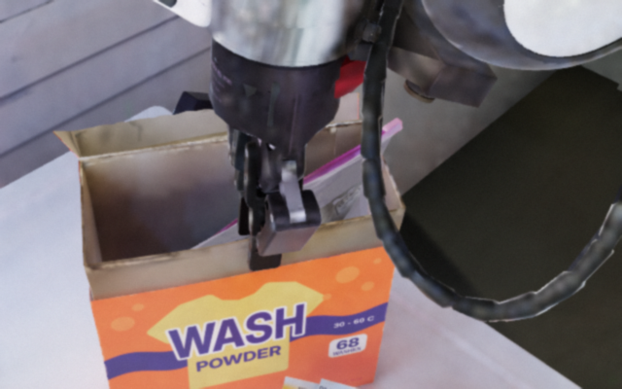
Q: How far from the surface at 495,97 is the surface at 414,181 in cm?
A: Estimated: 39 centimeters.
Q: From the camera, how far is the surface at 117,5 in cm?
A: The depth is 110 centimeters.
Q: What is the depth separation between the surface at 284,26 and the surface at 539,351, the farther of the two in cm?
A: About 150 centimeters.
